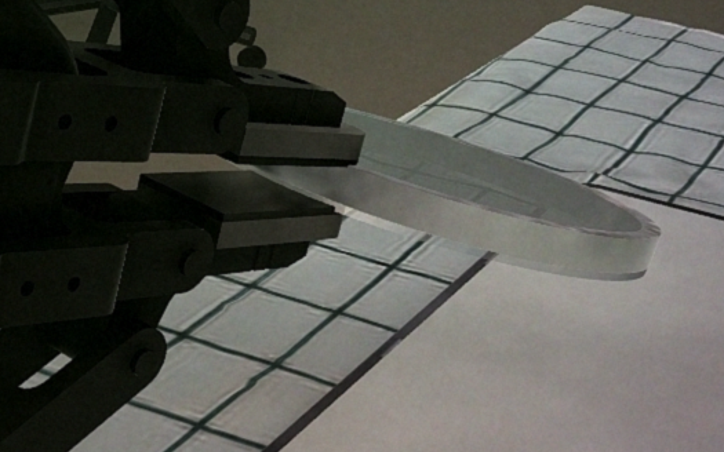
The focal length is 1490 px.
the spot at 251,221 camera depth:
26.8 cm.
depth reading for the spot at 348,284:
58.8 cm.
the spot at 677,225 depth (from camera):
64.6 cm.
